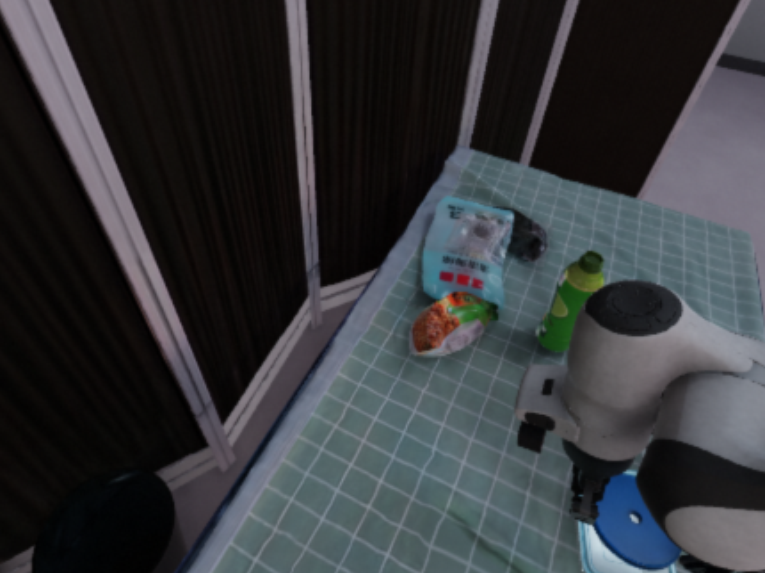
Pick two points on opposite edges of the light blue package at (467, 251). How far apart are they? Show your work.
Physical span ≈ 16.8 cm
Endpoints: (423, 244), (505, 257)
Span in pixels = √((505 - 423)² + (257 - 244)²) = 83 px
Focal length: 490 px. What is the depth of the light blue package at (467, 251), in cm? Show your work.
Distance = focal length × physical span / span in pixels = 490 × 16.8 / 83 = 99.2 cm
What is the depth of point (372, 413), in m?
0.757
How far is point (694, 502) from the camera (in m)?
0.321
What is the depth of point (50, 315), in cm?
74.1
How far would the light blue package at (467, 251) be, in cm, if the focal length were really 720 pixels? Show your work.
Distance = focal length × physical span / span in pixels = 720 × 16.8 / 83 = 145.7 cm
